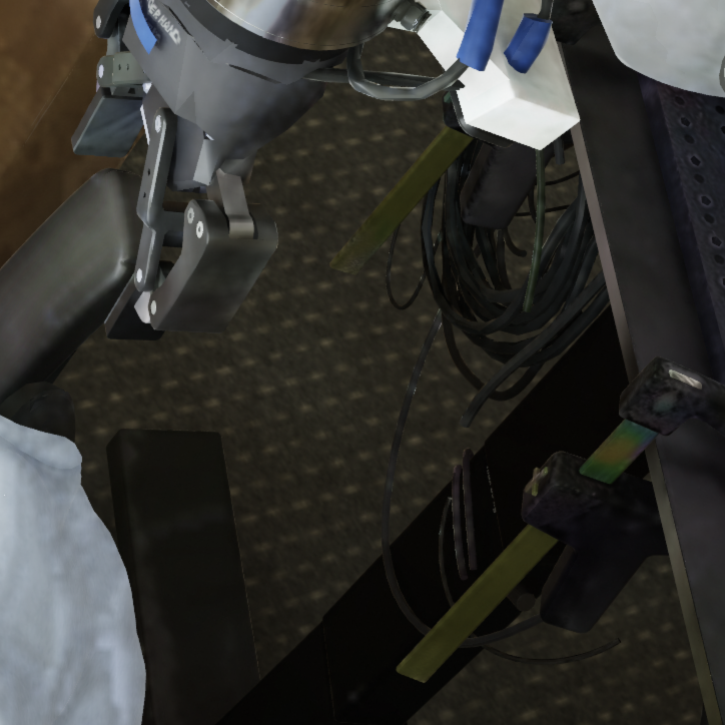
(1) What is the depth value of the spot at pixel column 281, row 392 (metres)? Digits only.
Solution: 2.25
(2) Which lies at a shorter distance from the camera: the cord located at column 541, row 158 or the spot at pixel column 407, row 382?
Solution: cord located at column 541, row 158
(3) Quick one: depth of the spot at pixel column 439, row 407 (metres)? Digits only.
Solution: 2.32
(4) What's the z-distance of the spot at pixel column 614, row 515 from the camera (metres)? Digits only.
Solution: 1.38
(5) I'd like the distance from the camera to the spot at pixel column 251, row 678. Use metres. Digits only.
Solution: 1.99
(6) Is the spot at pixel column 580, row 675 or the spot at pixel column 603, row 506 the nearer one?
Solution: spot at pixel column 603, row 506
